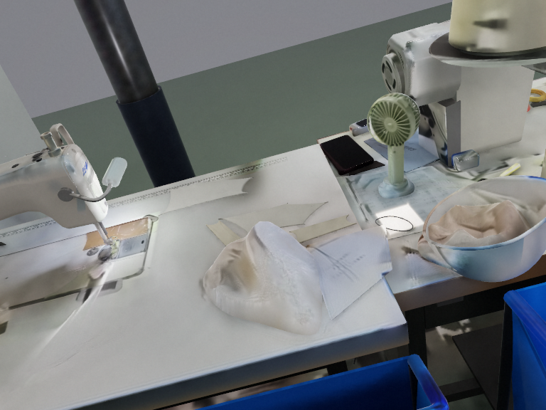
**Question:** What's the distance from my viewpoint to the paper sheet seen at (x=342, y=256)?
**Answer:** 666 mm

**Question:** What's the depth of the white fabric panel seen at (x=190, y=192) in this frame?
**Answer:** 945 mm

**Question:** checking depth order, the green handheld fan seen at (x=385, y=127) or the power bank seen at (x=354, y=131) nearer the camera?
**Answer:** the green handheld fan

**Question:** As seen in the photo, which lies farther from the camera: the spot at pixel (x=308, y=406) or the spot at pixel (x=66, y=319)?
**Answer:** the spot at pixel (x=66, y=319)

**Question:** From where this photo was taken, how far away is the white sewing machine seen at (x=73, y=194)?
**Answer:** 705 mm

